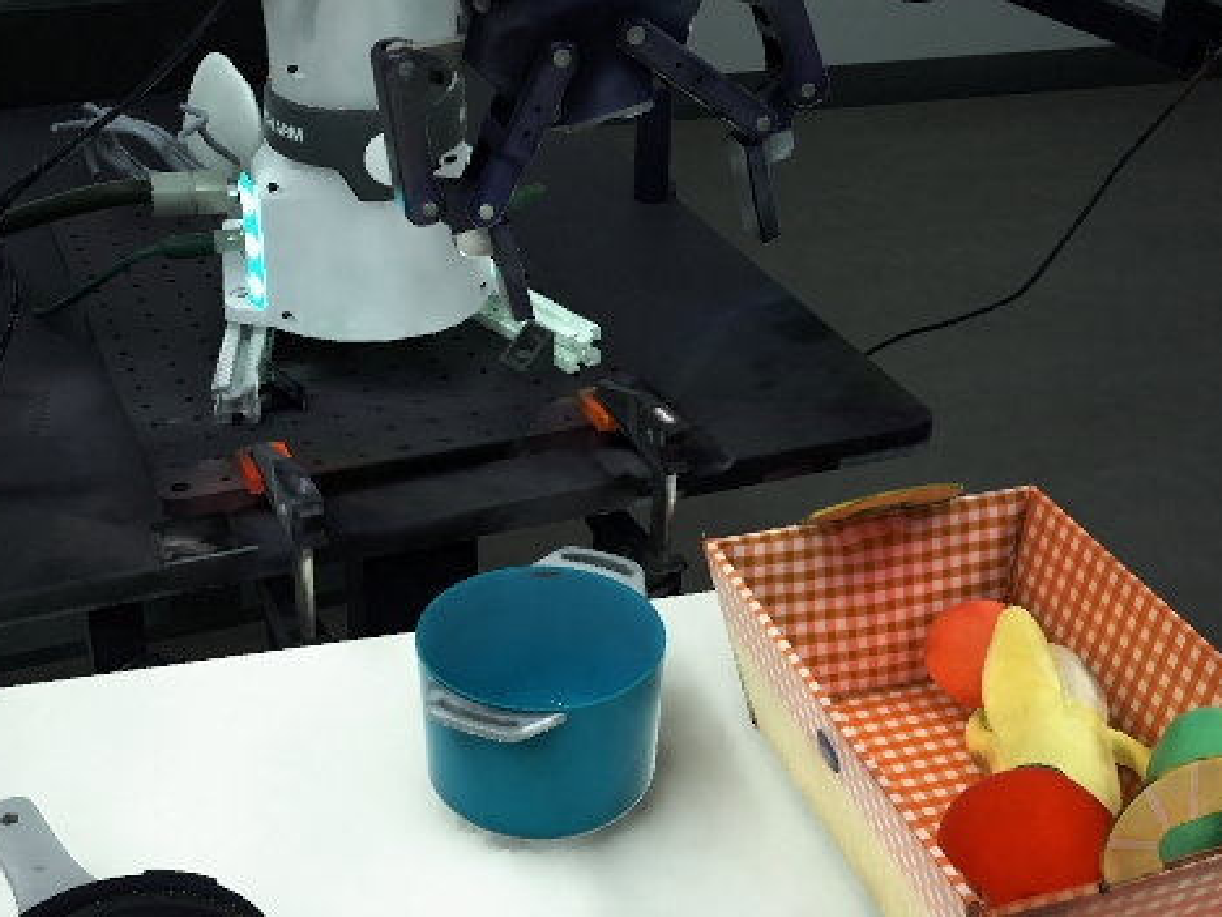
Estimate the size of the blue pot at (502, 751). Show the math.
Physical size: about 13.4 cm
Opposite edges: (533, 564), (557, 838)
Size in the image = sqrt((557 - 533)^2 + (838 - 564)^2) = 275 px
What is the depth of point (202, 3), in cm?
162.6
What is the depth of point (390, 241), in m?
1.076
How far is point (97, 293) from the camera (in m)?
1.229
